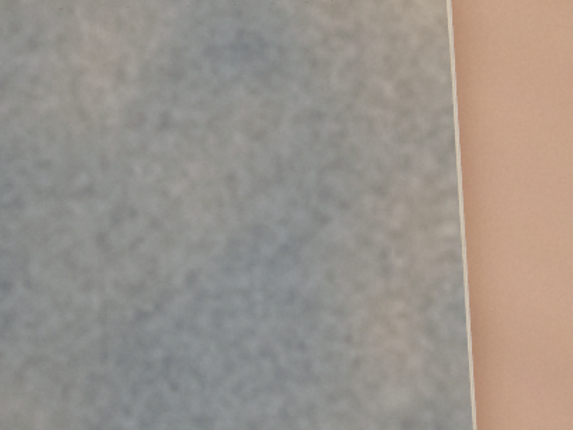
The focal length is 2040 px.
Pixel (252,294) appears at a camera distance of 7.1 inches.
Pixel (291,218) has a depth from the camera of 7.2 inches.
The camera is separated from pixel (304,330) by 7.1 inches.
